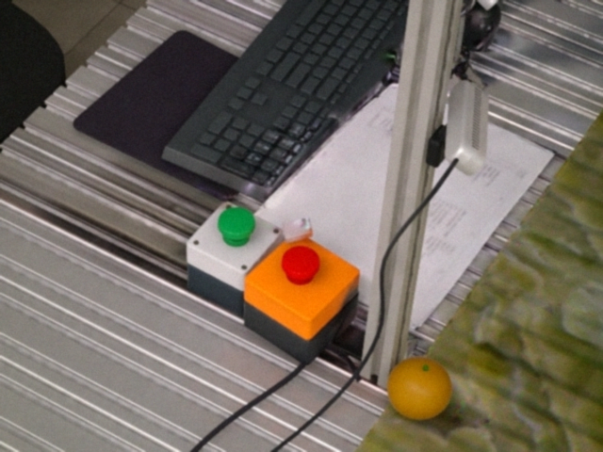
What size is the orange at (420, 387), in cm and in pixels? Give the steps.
Actual span ≈ 6.1 cm
Opposite edges: (387, 387), (452, 387)
Span in pixels = 452 - 387 = 65 px
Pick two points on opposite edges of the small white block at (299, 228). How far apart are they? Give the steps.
Actual span ≈ 2.9 cm
Opposite edges: (283, 233), (311, 226)
Span in pixels = √((311 - 283)² + (233 - 226)²) = 29 px
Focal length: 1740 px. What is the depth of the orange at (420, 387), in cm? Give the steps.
Distance from the camera = focal length × actual span / span in pixels = 1740 × 6.1 / 65 = 163.3 cm
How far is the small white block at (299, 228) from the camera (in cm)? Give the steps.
Distance from the camera = focal length × actual span / span in pixels = 1740 × 2.9 / 29 = 174.0 cm
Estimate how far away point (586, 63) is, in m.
2.004
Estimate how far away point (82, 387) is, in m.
1.674
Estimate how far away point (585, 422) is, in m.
1.667
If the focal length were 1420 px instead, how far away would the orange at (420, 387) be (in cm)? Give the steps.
Distance from the camera = focal length × actual span / span in pixels = 1420 × 6.1 / 65 = 133.3 cm
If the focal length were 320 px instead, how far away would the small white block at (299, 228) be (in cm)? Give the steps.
Distance from the camera = focal length × actual span / span in pixels = 320 × 2.9 / 29 = 32.0 cm
